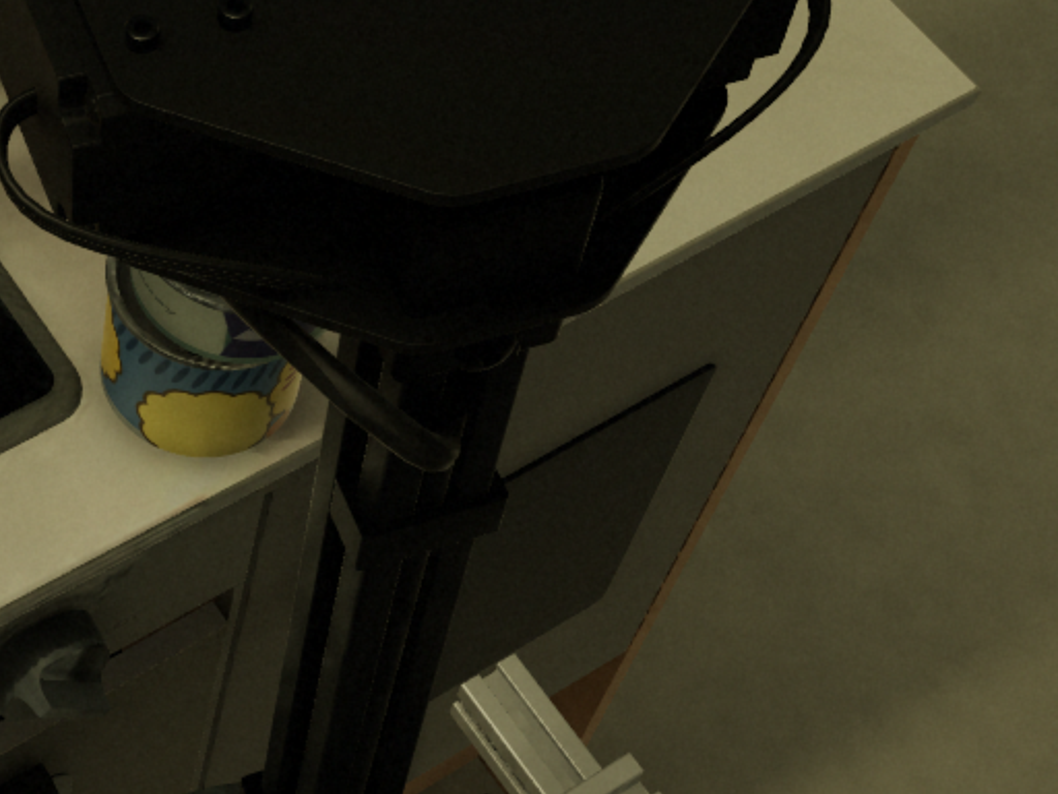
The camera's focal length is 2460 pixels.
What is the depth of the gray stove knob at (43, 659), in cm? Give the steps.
Physical span ≈ 2.8 cm
Edges: (41, 622), (48, 717)
Apparent span = sqrt((48 - 41)^2 + (717 - 622)^2) = 95 px
Depth = focal length * physical span / apparent span = 2460 * 2.8 / 95 = 72.5 cm
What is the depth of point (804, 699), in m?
1.461
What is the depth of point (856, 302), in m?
1.630
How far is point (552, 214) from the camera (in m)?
0.304
